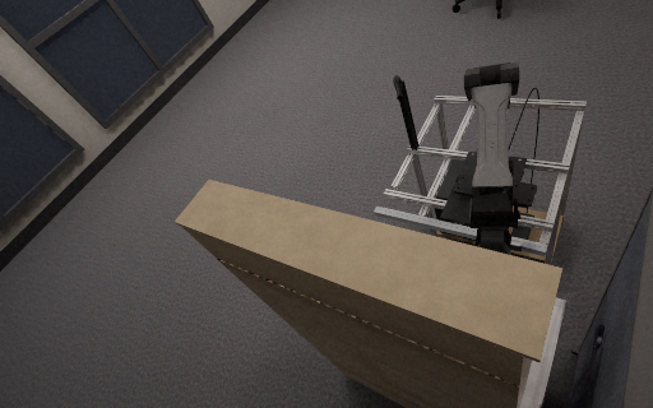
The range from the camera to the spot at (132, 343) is 2.0m.
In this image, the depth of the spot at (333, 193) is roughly 2.1m.
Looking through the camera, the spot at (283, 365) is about 1.6m away.
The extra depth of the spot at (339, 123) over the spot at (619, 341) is 1.9m.
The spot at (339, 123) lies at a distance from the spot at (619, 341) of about 2.1m.
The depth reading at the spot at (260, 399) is 1.6m.
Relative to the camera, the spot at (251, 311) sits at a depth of 1.8m.
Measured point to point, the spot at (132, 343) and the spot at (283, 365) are 0.9m apart.
